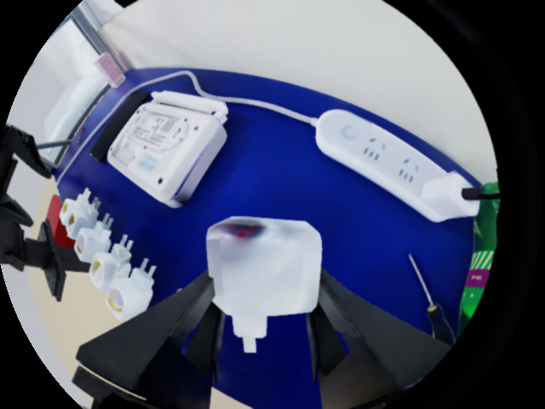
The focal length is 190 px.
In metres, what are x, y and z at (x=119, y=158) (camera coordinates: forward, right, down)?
(0.201, -0.211, -0.064)

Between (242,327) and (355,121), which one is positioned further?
(355,121)

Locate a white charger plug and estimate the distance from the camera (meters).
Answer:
[440,193], 0.119 meters

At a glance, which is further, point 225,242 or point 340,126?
point 340,126

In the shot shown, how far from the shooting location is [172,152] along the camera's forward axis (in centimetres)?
18.8

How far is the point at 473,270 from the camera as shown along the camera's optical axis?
121 mm

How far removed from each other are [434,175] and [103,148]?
1.685ft

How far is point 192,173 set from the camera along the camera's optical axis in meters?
0.194

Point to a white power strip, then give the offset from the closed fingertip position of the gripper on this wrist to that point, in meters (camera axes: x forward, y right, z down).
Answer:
[345, 148], offset (0.076, 0.076, -0.091)

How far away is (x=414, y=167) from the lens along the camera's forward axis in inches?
6.29

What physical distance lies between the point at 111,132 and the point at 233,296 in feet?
1.315

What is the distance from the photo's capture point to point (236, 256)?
7.0cm

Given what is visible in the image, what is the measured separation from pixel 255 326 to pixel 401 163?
19.1cm

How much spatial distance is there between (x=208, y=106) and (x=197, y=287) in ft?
0.717

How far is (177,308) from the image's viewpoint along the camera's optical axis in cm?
5.0

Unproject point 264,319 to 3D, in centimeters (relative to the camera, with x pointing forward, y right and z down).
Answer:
(7.8, -0.4, 5.3)

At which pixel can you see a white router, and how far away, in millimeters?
[185, 192], 195 millimeters

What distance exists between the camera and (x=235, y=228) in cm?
7.2

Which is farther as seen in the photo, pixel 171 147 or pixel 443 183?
pixel 171 147

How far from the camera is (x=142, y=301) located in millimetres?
157
